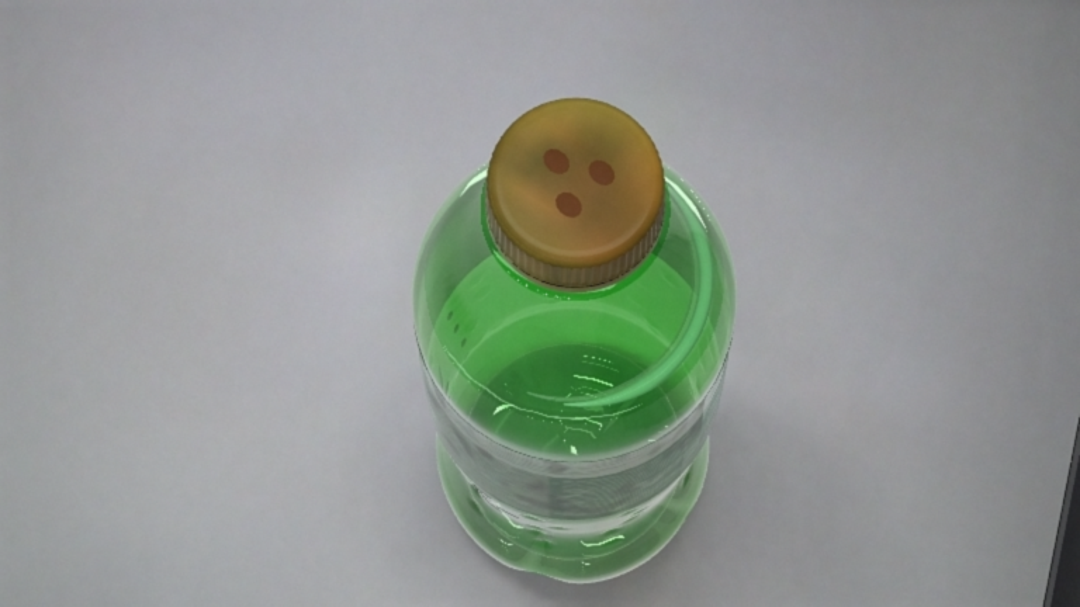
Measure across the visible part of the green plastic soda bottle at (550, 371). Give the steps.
Real size ~ 5.7 cm
Edges: (420, 369), (725, 374)
Apparent size = sqrt((725 - 420)**2 + (374 - 369)**2) = 305 px
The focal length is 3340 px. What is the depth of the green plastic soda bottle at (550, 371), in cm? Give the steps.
Distance = focal length * real size / apparent size = 3340 * 5.7 / 305 = 62.4 cm
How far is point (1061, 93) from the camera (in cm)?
81.6
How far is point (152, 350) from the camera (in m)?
0.802
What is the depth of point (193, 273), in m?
0.807
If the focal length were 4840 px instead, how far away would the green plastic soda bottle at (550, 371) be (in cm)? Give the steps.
Distance = focal length * real size / apparent size = 4840 * 5.7 / 305 = 90.5 cm
